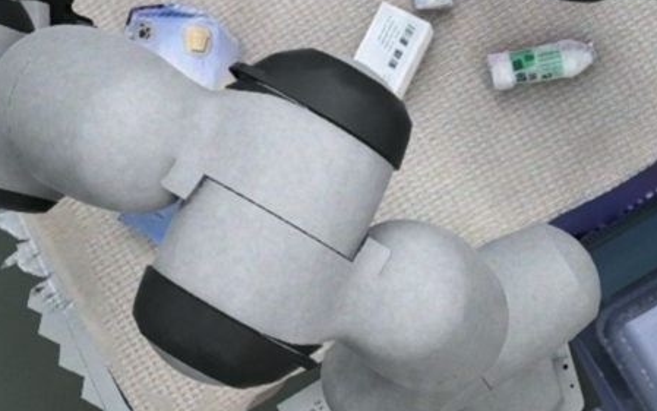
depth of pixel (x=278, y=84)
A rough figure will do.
about 0.7 meters
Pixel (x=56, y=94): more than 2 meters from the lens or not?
no
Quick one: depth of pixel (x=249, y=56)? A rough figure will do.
about 1.4 meters
